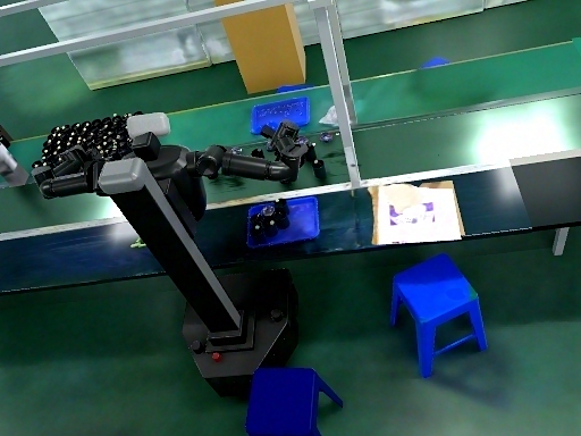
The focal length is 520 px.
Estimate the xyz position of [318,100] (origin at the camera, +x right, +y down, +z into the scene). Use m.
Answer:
(0.157, -0.664, 2.954)

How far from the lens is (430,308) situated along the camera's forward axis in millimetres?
2301

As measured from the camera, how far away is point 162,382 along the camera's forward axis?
2.919 m

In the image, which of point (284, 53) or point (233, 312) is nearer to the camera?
point (233, 312)

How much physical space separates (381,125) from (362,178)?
0.372m

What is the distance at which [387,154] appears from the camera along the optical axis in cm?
255.8

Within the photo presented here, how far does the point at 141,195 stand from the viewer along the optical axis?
182.0 centimetres

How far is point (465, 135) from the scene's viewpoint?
2.515m

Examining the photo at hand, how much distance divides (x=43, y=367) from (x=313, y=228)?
1993 mm

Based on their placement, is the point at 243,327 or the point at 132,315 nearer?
the point at 243,327

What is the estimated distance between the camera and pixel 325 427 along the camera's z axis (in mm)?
2550

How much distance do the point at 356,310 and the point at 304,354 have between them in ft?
1.246

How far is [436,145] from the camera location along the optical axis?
8.264 feet

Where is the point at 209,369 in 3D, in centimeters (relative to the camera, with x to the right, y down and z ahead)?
(-40.0, 74.8, 258.0)

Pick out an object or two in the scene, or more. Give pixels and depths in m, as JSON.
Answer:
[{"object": "post", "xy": [335, 89], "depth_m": 2.042}, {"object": "green conveyor belt", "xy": [546, 116], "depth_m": 2.471}, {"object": "blue plastic stool", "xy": [439, 293], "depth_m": 2.335}]

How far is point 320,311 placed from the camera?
2.964 m

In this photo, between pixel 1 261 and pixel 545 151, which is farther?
pixel 1 261

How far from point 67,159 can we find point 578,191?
7.322ft
